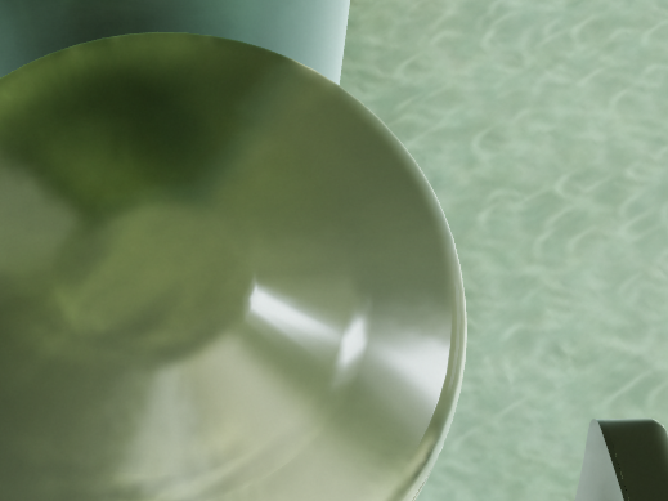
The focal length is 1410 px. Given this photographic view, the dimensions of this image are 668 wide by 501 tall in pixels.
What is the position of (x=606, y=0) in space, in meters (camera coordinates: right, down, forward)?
(0.062, -0.057, 0.322)

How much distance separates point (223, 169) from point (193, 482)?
3.3 cm

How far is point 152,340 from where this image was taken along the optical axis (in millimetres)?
140

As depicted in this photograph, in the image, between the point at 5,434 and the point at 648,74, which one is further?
the point at 648,74

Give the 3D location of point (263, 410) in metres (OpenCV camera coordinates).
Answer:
(-0.007, 0.016, 0.142)

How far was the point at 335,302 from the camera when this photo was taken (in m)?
0.147

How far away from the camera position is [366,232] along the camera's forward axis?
0.152 meters

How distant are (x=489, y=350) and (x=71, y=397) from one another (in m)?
0.163

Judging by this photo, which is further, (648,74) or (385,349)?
(648,74)

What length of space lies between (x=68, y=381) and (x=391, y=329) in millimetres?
34

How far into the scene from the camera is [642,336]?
295 mm

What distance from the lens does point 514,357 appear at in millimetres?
292

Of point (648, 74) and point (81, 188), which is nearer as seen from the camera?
point (81, 188)

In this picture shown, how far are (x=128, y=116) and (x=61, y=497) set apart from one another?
1.65 inches

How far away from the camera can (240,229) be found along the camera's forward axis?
145 mm

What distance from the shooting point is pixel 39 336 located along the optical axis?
0.142 m

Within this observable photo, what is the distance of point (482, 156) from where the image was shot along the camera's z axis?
0.307 m

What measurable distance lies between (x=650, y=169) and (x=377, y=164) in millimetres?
164

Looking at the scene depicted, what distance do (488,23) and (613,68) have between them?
0.097ft

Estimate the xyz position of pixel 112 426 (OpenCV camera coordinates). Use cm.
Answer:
(-2.2, 1.8, 14.0)

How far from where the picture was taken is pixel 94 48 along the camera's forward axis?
0.527ft
